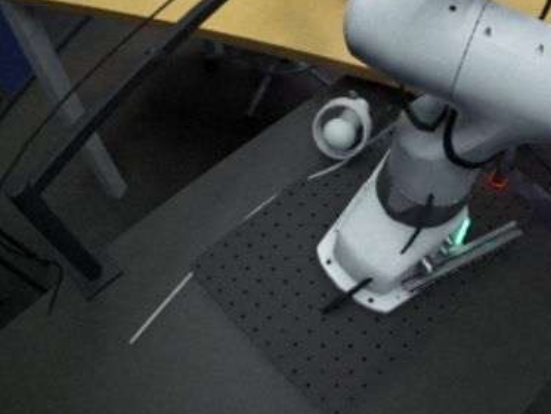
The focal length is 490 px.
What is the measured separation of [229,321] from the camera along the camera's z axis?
66.2 centimetres

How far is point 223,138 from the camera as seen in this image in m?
2.014

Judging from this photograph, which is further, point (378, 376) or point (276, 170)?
point (276, 170)

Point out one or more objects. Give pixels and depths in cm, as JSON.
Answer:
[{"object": "controller", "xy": [346, 123], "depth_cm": 74.2}]

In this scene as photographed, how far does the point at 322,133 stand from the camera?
2.483ft

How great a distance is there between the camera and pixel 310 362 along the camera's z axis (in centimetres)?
61.2

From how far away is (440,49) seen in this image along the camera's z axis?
0.379 metres

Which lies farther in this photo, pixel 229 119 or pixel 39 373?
pixel 229 119

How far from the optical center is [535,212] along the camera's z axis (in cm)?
70.9

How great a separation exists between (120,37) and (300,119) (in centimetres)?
194.7

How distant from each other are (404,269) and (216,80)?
177.3 cm

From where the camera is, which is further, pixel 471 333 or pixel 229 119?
pixel 229 119

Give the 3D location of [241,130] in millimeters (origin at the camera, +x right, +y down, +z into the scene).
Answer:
(-144, -316, 2027)

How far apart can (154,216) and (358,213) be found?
0.326 m

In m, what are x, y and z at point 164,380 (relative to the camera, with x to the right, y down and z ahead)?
(-0.152, 0.234, 0.624)

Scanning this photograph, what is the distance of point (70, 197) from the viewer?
1.925 m

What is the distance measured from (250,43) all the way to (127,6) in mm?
299

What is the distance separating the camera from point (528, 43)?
35.0 cm
